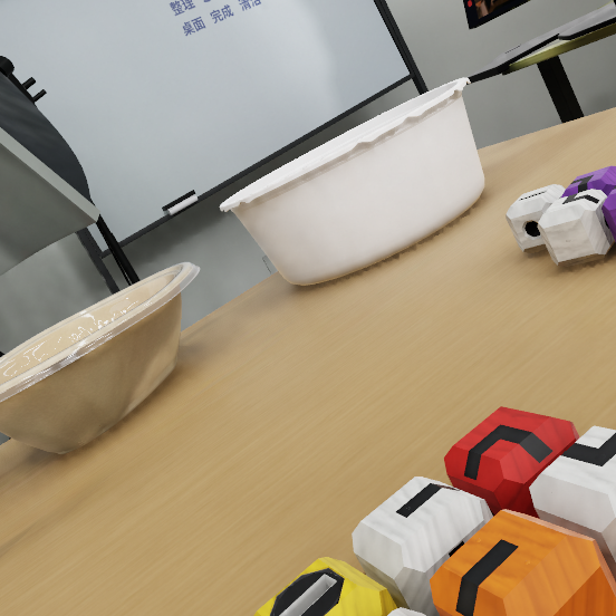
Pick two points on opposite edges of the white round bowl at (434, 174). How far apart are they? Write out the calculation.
Physical size ≈ 18.9 cm
Opposite edges: (262, 249), (472, 139)
Size in pixels = sqrt((472 - 262)^2 + (249 - 139)^2) = 237 px
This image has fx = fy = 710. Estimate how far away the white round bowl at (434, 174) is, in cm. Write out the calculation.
Distance = focal length * physical size / size in pixels = 710 * 18.9 / 237 = 56.6 cm
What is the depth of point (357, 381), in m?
0.347
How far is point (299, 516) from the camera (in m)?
0.255
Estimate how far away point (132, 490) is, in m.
0.361
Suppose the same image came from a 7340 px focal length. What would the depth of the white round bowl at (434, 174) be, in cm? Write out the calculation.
Distance = focal length * physical size / size in pixels = 7340 * 18.9 / 237 = 585.3 cm
